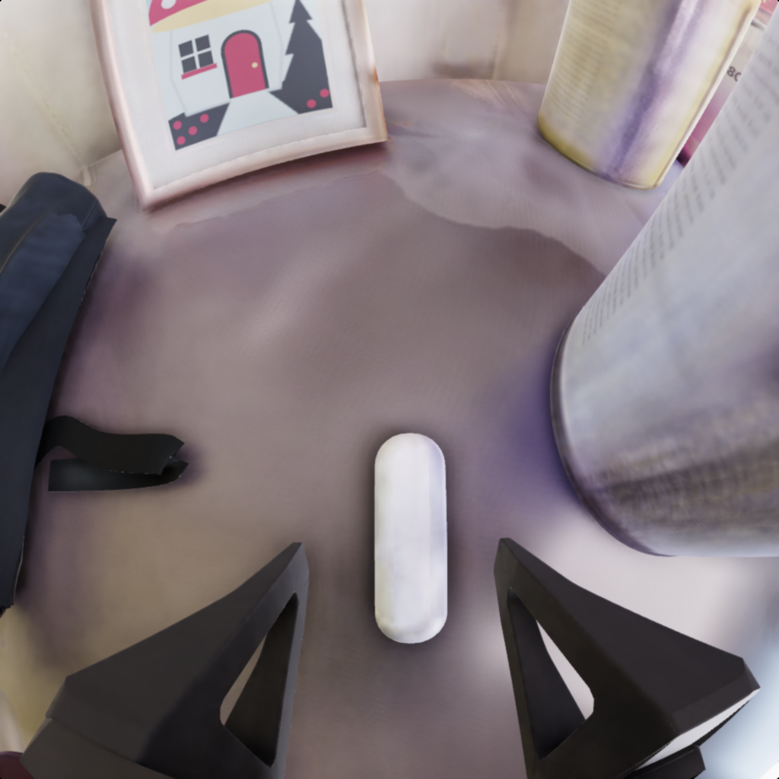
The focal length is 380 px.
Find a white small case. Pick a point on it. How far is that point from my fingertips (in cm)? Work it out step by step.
Where the fingertips would meet: pixel (401, 558), depth ≈ 10.1 cm
White small case: pixel (402, 589), depth ≈ 10.3 cm
Ahead = object depth - fingertip depth = 10.3 - 10.1 = 0.2 cm
Right of the fingertips ≈ 0.0 cm
Down from the fingertips ≈ 1.1 cm
Distance = sqrt(ahead^2 + right^2 + down^2) = sqrt(0.2^2 + 0.0^2 + 1.1^2) = 1.1 cm
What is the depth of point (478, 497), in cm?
12.8
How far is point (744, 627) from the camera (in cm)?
9.9
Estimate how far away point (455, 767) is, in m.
0.092
